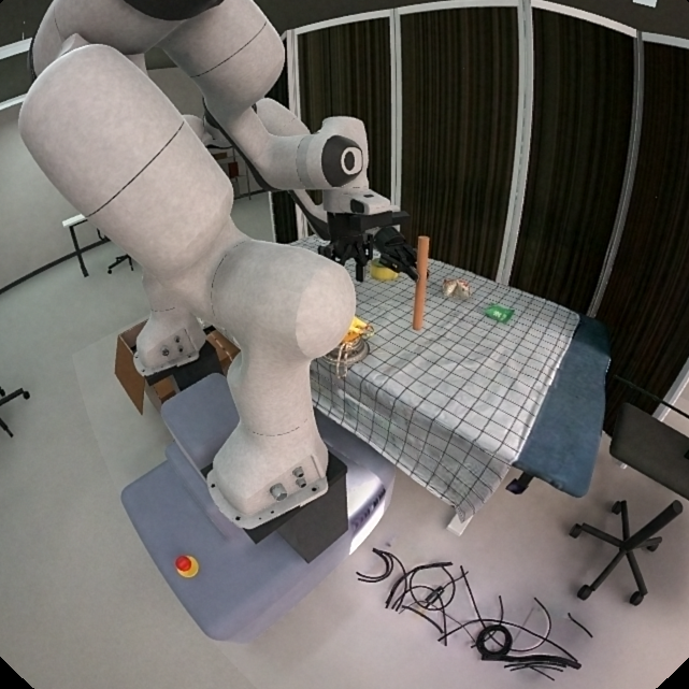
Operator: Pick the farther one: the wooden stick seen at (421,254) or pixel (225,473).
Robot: I think the wooden stick seen at (421,254).
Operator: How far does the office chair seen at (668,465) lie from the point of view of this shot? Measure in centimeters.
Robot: About 60.3cm from the camera.
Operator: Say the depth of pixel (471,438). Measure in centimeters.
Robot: Depth: 59.3cm.
